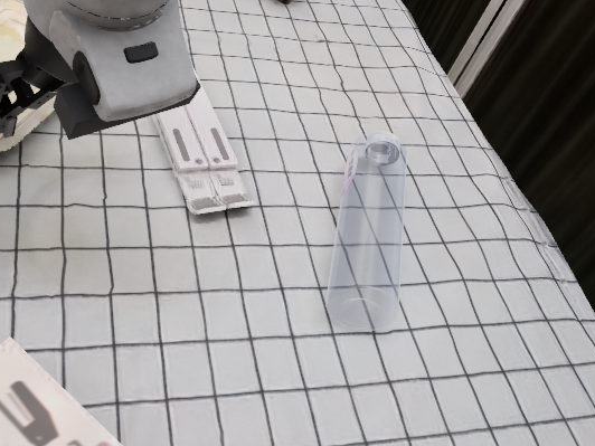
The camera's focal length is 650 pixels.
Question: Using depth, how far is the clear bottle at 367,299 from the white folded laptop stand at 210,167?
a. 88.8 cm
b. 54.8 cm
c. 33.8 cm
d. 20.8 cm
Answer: d

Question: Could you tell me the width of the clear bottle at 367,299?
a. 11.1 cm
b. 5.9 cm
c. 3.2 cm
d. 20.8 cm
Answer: b

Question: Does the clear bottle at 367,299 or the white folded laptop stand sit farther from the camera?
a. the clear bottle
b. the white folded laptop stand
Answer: b

